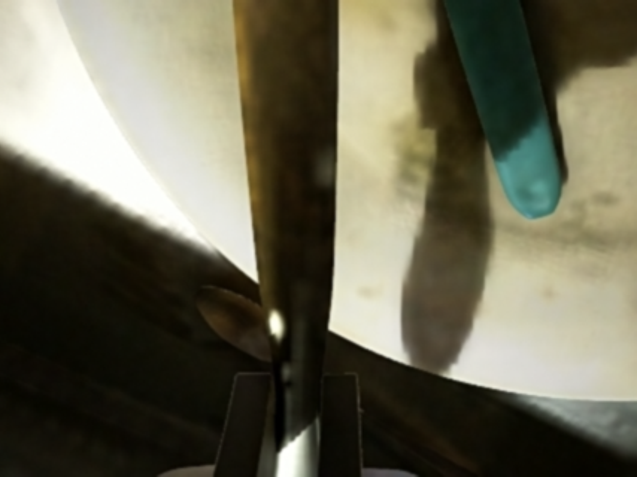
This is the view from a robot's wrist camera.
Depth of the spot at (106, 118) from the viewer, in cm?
Close to 21.4 centimetres.
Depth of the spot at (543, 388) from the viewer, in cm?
The depth is 21.1 centimetres.
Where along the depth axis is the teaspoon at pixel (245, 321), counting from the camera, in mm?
About 248 millimetres from the camera.
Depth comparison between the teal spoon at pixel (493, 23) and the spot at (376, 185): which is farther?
That's the spot at (376, 185).
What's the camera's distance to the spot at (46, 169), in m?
Approximately 0.227 metres.
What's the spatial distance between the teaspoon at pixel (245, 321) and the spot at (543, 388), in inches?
That's roughly 4.1 inches.
